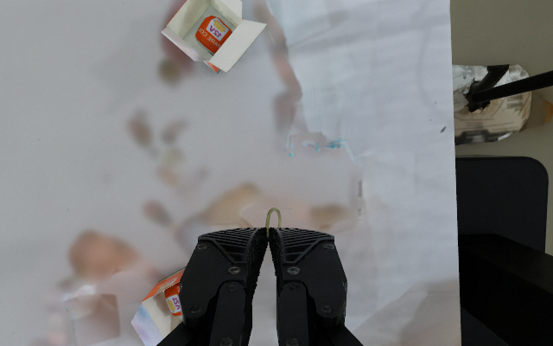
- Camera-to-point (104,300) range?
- ~0.354 m
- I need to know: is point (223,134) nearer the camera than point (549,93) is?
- yes
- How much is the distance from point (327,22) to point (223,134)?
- ~0.156 m
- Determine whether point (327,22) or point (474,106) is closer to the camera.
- point (327,22)
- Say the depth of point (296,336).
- ~0.092 m
